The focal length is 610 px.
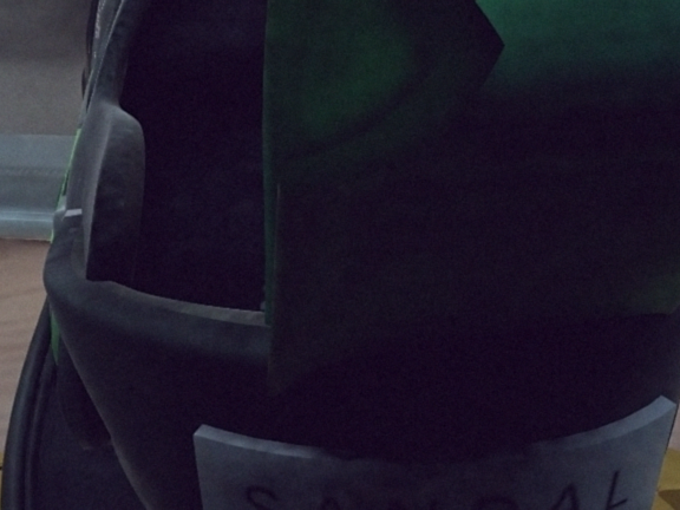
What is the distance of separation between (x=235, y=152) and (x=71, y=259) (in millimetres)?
71

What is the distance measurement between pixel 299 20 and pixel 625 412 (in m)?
0.025

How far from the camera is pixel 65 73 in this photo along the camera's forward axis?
0.714 feet

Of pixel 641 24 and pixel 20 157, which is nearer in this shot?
pixel 641 24

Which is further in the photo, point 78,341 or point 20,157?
point 20,157

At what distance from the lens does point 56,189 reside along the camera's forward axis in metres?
0.176

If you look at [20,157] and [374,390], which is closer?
[374,390]

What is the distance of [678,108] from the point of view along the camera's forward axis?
1.9cm

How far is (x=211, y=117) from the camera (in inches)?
4.61

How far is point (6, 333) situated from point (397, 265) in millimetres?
162

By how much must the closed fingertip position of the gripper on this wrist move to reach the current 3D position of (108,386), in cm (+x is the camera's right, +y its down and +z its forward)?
(-1.0, -2.3, -6.1)

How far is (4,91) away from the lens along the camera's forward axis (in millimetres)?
213

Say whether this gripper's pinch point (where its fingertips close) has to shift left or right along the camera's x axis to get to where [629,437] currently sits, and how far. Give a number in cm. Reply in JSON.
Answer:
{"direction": "right", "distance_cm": 1.7}

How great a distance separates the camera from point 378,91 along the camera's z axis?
0.023 meters

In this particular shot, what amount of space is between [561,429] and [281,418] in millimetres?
13

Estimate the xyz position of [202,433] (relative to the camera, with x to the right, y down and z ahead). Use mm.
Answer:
(-7, 9, 30)

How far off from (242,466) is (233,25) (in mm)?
121

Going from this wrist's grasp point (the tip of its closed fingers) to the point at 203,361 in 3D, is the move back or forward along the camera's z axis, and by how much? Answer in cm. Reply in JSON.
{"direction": "back", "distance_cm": 6.8}

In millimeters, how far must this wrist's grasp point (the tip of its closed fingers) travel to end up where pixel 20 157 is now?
149

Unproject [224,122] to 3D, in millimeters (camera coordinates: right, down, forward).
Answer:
(-22, -25, 117)

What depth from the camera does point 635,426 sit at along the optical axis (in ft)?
0.102

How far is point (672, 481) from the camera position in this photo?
7.3 centimetres

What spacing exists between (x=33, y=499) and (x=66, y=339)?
0.137ft

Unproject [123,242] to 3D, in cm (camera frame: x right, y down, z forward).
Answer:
(-1.2, -0.1, 3.4)

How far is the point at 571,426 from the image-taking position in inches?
1.17
